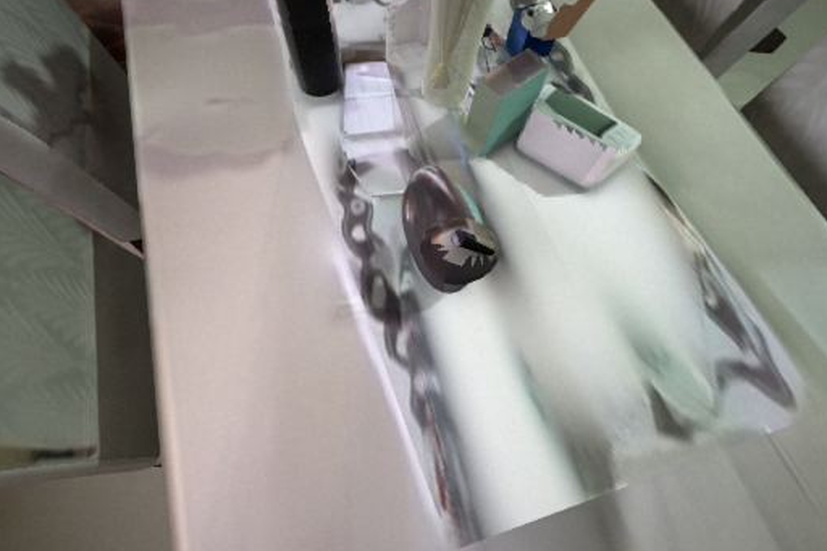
depth of the black water bottle located at (314, 39): 59.3 cm
the white notepad width, estimated: 7.8 cm
estimated depth of the pale cream vase: 56.1 cm
closer to viewer the green box vs the white notepad: the green box
